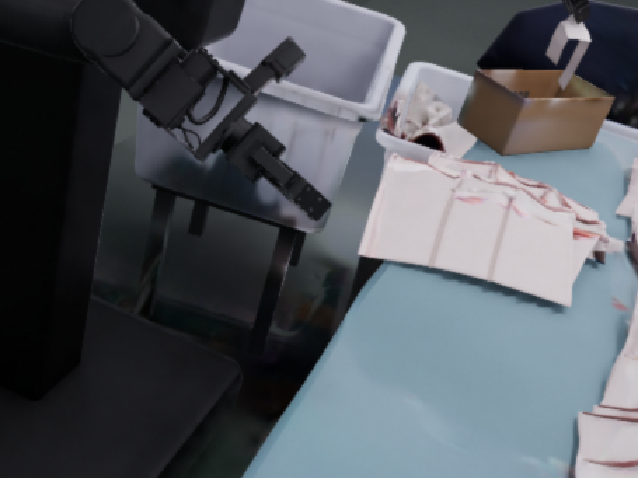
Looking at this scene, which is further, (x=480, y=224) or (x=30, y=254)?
(x=30, y=254)

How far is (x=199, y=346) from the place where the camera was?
73.96 inches

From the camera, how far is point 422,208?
4.044ft

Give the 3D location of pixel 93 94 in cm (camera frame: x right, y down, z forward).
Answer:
(-35.3, -22.6, 135.9)

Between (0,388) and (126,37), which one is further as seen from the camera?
(0,388)

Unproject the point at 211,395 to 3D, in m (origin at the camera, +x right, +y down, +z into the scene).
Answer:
(-0.217, 0.316, 1.763)

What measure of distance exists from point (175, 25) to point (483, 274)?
21.10 inches

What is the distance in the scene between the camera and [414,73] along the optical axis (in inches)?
94.44

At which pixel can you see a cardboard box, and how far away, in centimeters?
(578, 117), 163.3 centimeters

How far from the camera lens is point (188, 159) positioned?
1918 mm

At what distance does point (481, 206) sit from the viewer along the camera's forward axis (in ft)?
4.088

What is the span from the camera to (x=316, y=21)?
2.383m

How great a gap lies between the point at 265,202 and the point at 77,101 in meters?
0.671

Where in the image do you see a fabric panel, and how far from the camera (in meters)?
[417,231], 1.192 meters

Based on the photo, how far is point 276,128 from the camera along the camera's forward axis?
1.834 meters

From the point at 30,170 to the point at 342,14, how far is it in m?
1.208

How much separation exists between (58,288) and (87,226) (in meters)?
0.117

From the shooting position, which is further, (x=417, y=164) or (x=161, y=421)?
(x=161, y=421)

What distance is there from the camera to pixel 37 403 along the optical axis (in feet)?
5.343
